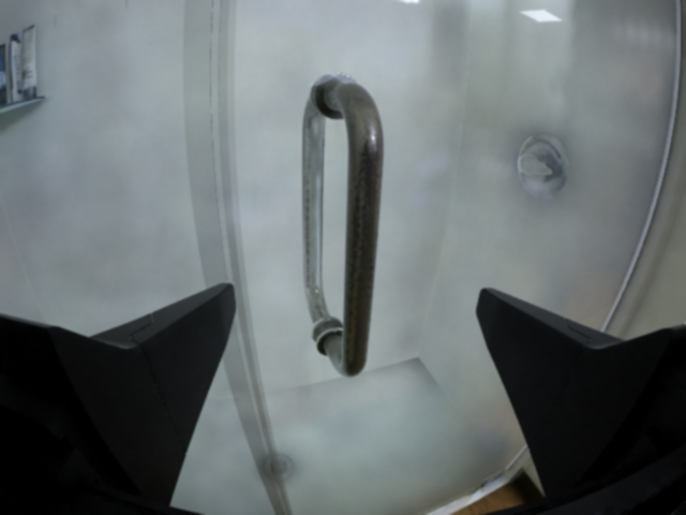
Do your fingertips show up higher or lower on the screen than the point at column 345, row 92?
lower
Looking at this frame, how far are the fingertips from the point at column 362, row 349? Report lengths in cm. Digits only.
11.9
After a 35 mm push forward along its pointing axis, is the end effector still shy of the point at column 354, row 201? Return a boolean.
true
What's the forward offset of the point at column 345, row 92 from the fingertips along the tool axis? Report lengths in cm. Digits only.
8.4
